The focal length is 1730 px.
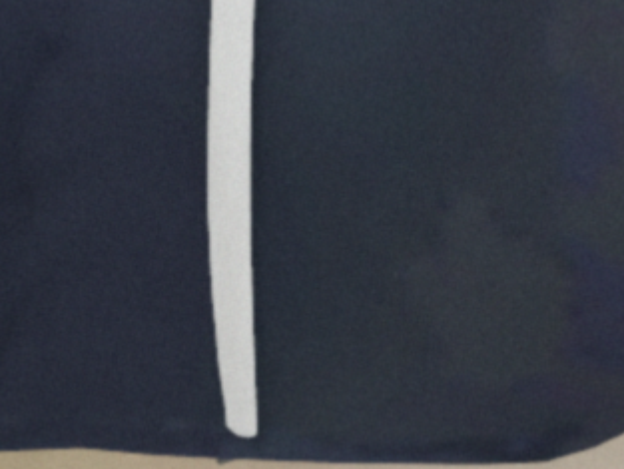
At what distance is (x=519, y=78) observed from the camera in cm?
16.6

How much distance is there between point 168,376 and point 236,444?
1.3 centimetres

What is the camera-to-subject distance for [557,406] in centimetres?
19.0

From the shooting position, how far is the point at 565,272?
17.8 cm

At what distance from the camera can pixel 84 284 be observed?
18.3 cm

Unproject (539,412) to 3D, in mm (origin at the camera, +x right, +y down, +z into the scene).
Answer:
(25, 19, 191)

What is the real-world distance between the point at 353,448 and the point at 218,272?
0.099 ft

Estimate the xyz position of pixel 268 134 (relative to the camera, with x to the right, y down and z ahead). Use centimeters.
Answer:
(-0.4, -1.0, 17.1)

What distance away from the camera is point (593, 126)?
0.168m

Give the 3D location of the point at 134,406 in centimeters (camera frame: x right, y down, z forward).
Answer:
(-2.0, 1.9, 19.4)

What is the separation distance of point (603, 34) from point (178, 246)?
0.160 ft

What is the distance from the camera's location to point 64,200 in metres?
0.176

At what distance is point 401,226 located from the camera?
0.580 feet

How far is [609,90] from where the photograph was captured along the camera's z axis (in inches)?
6.52

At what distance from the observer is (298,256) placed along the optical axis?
0.590ft
